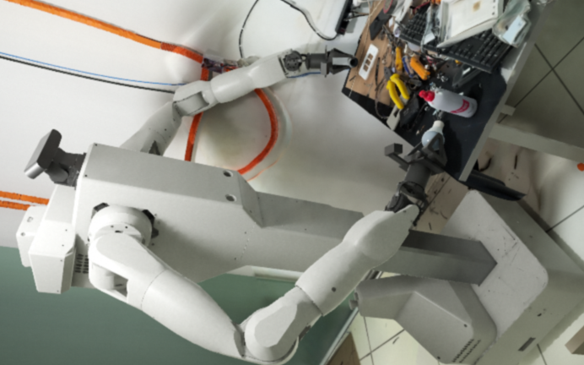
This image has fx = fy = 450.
How much deeper does the white rectangular tray @ (x=479, y=7) sit in the image than the clear plastic bag @ (x=518, y=24)?
[a] 0.15 m
[b] 0.10 m
Answer: a
How far does the brown cardboard sheet @ (x=364, y=90) lie from the point of view of this shot?
[a] 0.51 m
[b] 0.75 m
[c] 1.67 m
[d] 1.12 m
Answer: c
the depth at the point at (x=377, y=58)?
[a] 0.81 m
[b] 6.39 m
[c] 1.62 m
[d] 3.21 m
Answer: c
Please give distance of the clear plastic bag @ (x=518, y=24) from the brown cardboard sheet @ (x=364, y=90).
[a] 0.42 m
[b] 0.74 m
Answer: b
Depth of the white bottle @ (x=467, y=104) from the viewer?
[a] 1.55 m
[b] 1.09 m
[c] 3.13 m
[d] 2.20 m
Answer: b
What distance separates the black keyboard @ (x=489, y=56) from the camera?
[a] 1.03 m
[b] 1.60 m
[c] 0.66 m
Answer: a
